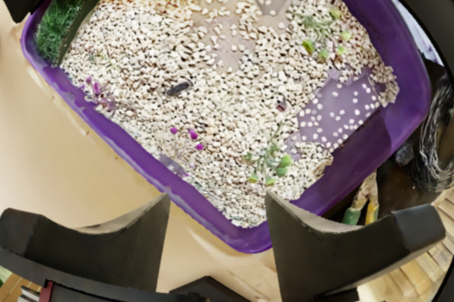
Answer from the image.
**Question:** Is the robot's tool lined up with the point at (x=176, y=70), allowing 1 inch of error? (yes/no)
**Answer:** No

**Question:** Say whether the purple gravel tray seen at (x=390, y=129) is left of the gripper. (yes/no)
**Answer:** No

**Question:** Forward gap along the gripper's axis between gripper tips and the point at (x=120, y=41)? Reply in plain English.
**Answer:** Still 2.8 inches.

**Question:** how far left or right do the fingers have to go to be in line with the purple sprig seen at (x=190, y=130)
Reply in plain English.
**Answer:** From here, 0.8 inches to the left.

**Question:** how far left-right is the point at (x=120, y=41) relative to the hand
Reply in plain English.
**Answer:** Maybe 2.9 inches to the left.

